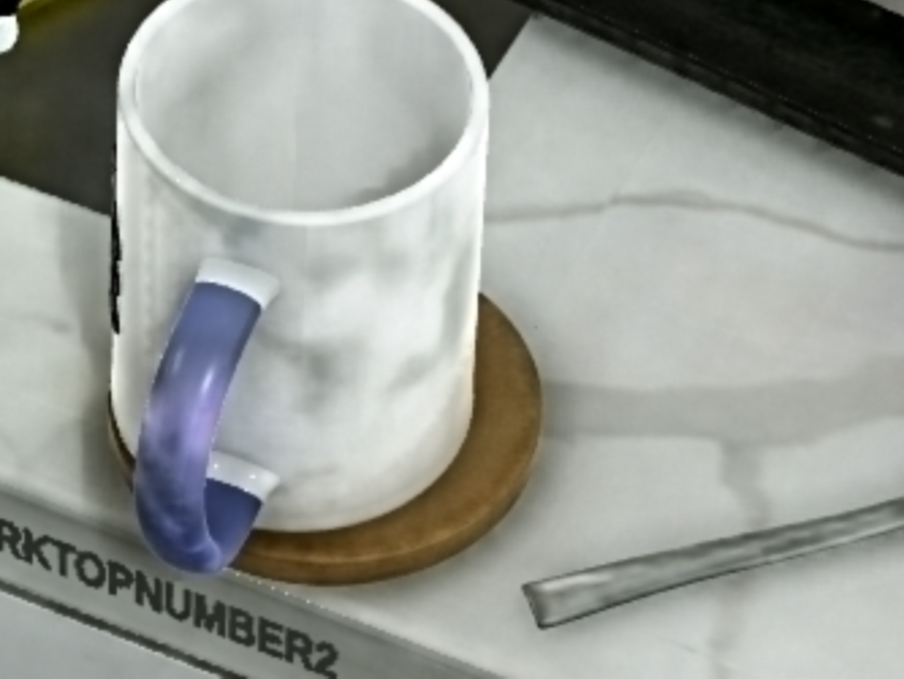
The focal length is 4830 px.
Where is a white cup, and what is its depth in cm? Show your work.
Location: (299, 240)
Endpoints: (111, 265), (480, 274)
Size in the image = √((480 − 111)² + (274 − 265)²) = 369 px
Actual size ≈ 7.9 cm
Depth = focal length × actual size ÷ size in the image = 4830 × 7.9 ÷ 369 = 103.4 cm
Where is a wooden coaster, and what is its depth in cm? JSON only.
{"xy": [430, 539], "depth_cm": 105.5}
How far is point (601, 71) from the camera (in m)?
1.18
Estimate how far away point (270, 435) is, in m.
1.03
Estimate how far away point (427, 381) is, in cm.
104.0
